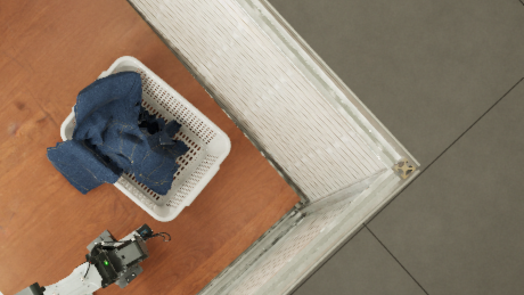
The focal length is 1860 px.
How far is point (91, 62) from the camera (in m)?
4.546
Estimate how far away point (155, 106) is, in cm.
454.4
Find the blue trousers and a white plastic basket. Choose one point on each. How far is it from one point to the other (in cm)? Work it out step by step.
Blue trousers: pixel (101, 128), depth: about 441.3 cm
White plastic basket: pixel (162, 211), depth: about 446.6 cm
Gap across the image: about 24.6 cm
Depth gap = 446.6 - 441.3 = 5.3 cm
Distance = sqrt(gap across the image^2 + depth gap^2) = sqrt(24.6^2 + 5.3^2) = 25.2 cm
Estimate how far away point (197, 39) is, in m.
4.321
